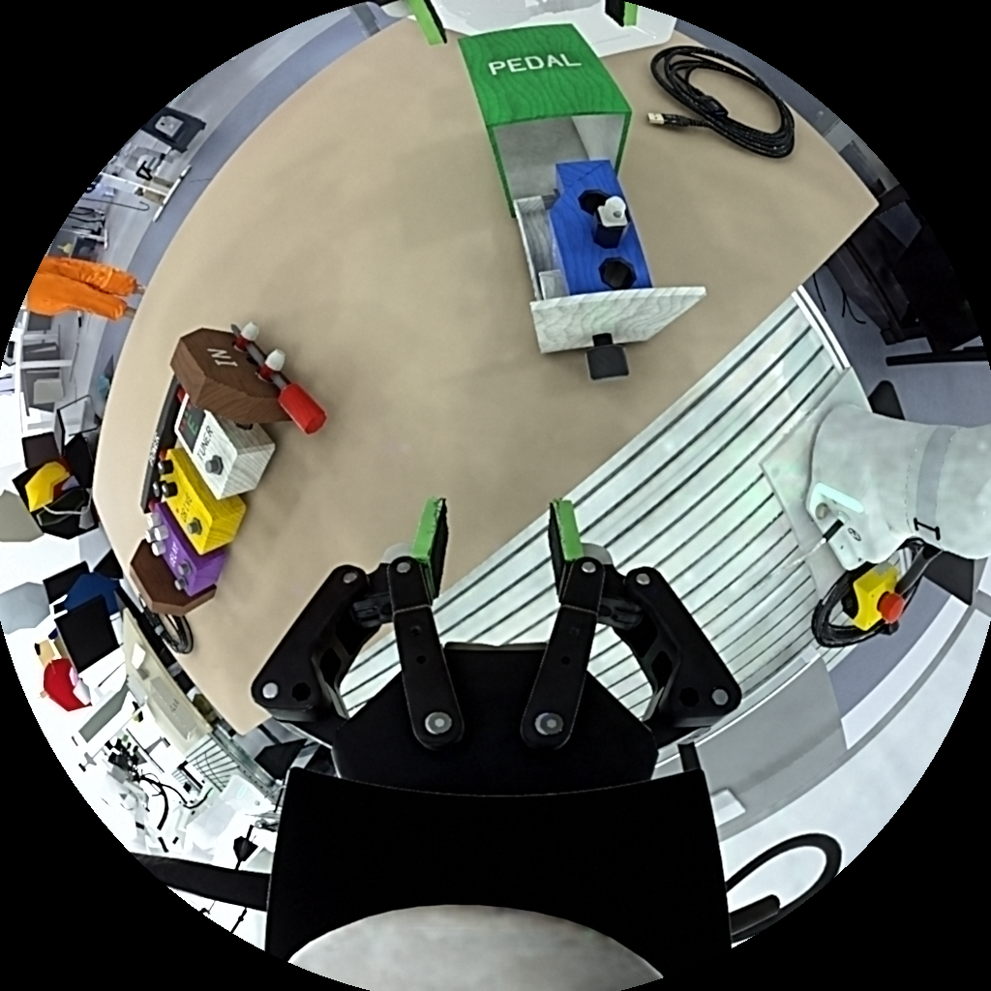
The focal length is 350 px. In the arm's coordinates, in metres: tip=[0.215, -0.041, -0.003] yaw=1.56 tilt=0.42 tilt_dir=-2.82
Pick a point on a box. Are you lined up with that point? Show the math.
Box: pixel (581, 107)
Going straight down, the gripper lands at: (516, 483)
Error right in the image ≈ 0.046 m
Error up in the image ≈ 0.204 m
Image right, in the arm's axes = (cos(yaw), sin(yaw)) = (cos(1.56), sin(1.56)) = (0.011, 1.000)
Image up, in the arm's axes = (-sin(yaw), cos(yaw)) = (-1.000, 0.011)
Move = error right · image right + error up · image up = 0.046 · (0.011, 1.000) + 0.204 · (-1.000, 0.011) = (-0.203, 0.048) m
Goal = tip + move = (0.215, -0.041) + (-0.203, 0.048) = (0.012, 0.007) m
Distance to move = √((-0.203)² + 0.048²) = 0.209 m
Lined up (within 0.02 m)? 0.209 ≥ 0.02, so no
